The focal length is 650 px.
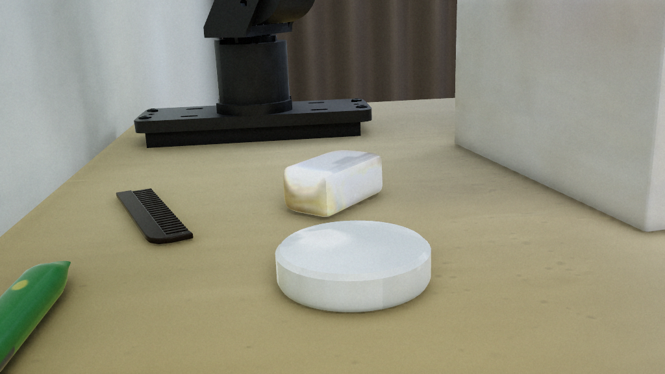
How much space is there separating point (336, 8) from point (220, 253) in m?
1.328

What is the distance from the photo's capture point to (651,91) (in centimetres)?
29.6

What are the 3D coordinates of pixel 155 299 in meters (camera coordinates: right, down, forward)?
(-0.071, 0.045, 0.261)

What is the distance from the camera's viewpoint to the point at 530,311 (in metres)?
0.239

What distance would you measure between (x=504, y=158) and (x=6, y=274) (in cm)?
30.4

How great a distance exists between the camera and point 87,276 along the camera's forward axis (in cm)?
28.6

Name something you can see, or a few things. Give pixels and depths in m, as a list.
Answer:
- white rounded case [321,186]: 0.341 m
- white round tin [337,258]: 0.253 m
- green stick [27,310]: 0.228 m
- black comb [151,216]: 0.353 m

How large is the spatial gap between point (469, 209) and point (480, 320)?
0.128 meters

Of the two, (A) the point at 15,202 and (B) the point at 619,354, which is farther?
(A) the point at 15,202

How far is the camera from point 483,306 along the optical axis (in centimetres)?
24.4

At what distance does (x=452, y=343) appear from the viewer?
0.720 ft

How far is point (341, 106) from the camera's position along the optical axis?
568 millimetres

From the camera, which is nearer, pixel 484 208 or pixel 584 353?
pixel 584 353

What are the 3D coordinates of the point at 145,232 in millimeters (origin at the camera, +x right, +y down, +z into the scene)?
(-94, 23, 327)

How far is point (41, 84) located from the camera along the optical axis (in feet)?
1.352

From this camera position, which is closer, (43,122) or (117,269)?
(117,269)

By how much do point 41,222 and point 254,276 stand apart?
154mm

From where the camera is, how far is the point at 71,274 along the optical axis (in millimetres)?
289
